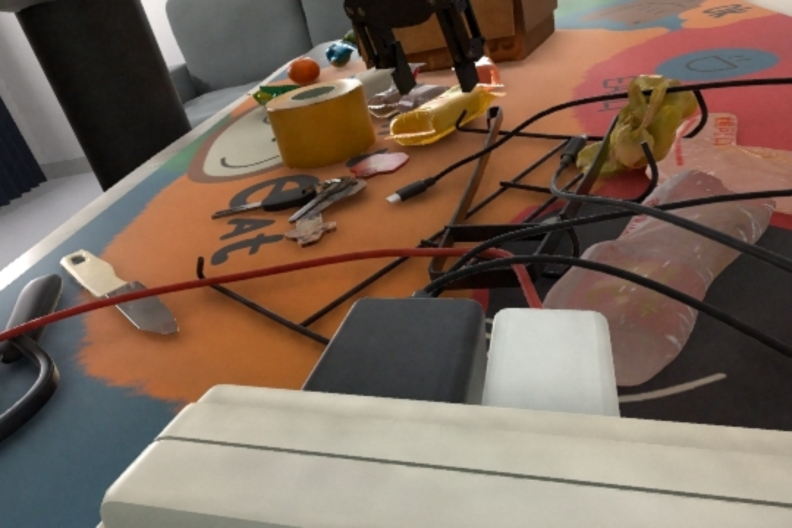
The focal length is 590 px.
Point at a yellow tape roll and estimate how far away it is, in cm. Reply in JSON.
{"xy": [327, 109], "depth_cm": 42.6}
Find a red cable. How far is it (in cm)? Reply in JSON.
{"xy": [0, 338], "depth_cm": 27.1}
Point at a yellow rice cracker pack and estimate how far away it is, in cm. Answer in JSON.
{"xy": [426, 128], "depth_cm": 41.9}
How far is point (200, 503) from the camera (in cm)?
8.8
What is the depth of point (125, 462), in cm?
20.4
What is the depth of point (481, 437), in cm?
9.6
